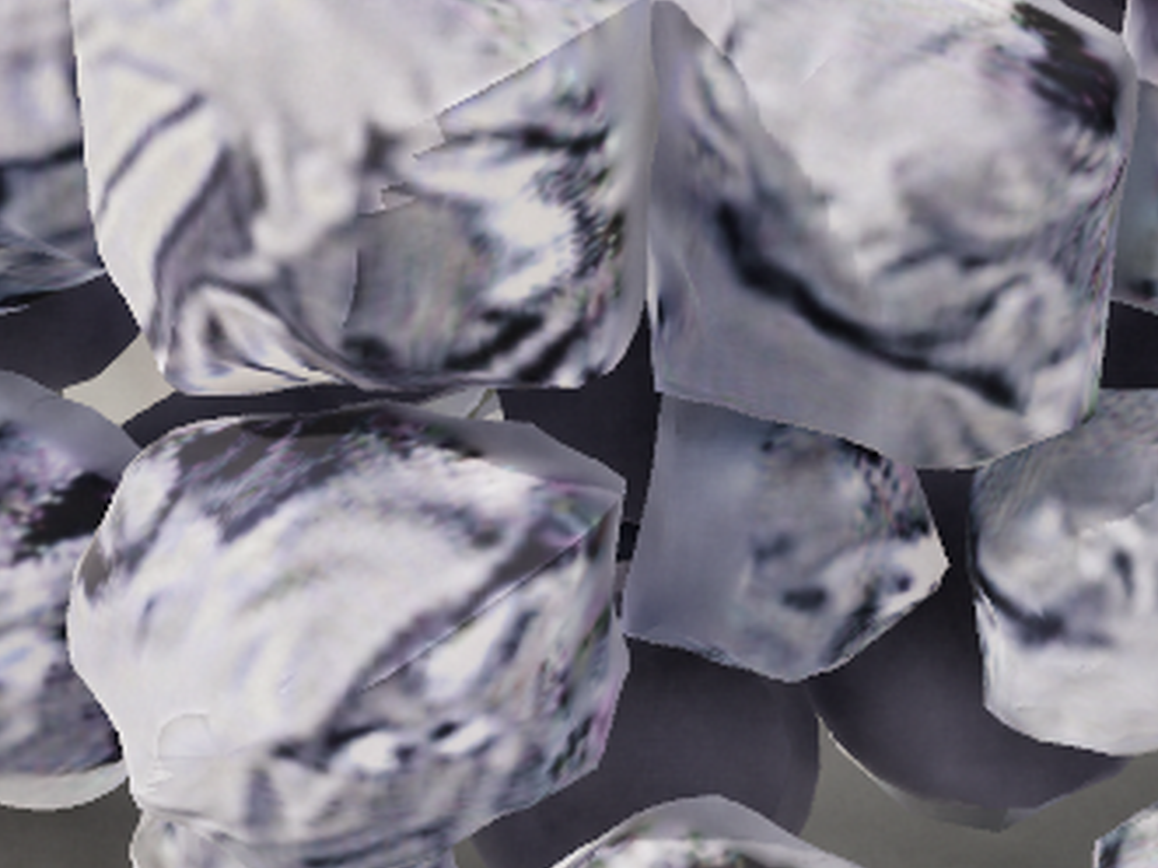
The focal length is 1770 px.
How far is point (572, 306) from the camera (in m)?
0.126
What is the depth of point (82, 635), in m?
0.137
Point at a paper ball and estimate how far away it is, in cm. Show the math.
Location: (316, 138)
Edges: (84, 125), (657, 114)
Apparent span = √((657 − 84)² + (125 − 114)²) = 573 px
Real span ≈ 3.9 cm
Depth = focal length × real span / apparent span = 1770 × 3.9 / 573 = 12.0 cm
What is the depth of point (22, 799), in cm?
15.5
